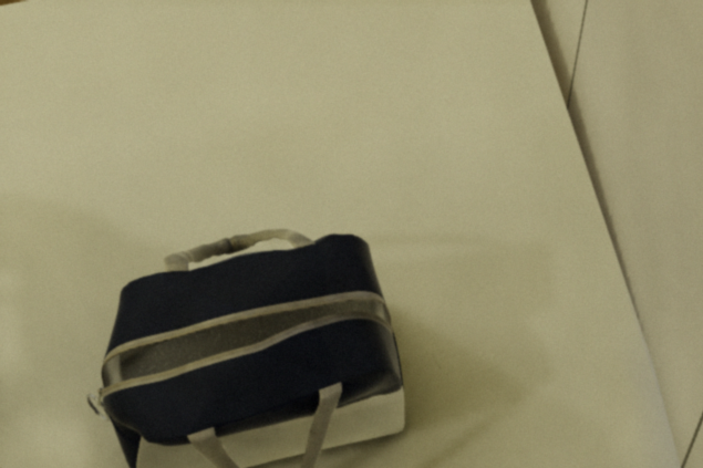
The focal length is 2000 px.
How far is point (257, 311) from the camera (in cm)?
156.0
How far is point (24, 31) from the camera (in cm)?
191.1
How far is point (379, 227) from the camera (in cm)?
183.0
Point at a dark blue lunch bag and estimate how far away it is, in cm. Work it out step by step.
Pixel: (228, 346)
Opposite edges: (110, 421), (395, 340)
Size in pixels = sqrt((395 - 110)^2 + (421 - 340)^2) = 296 px
Physical size: about 23.6 cm
Depth = focal length * physical size / size in pixels = 2000 * 23.6 / 296 = 159.5 cm
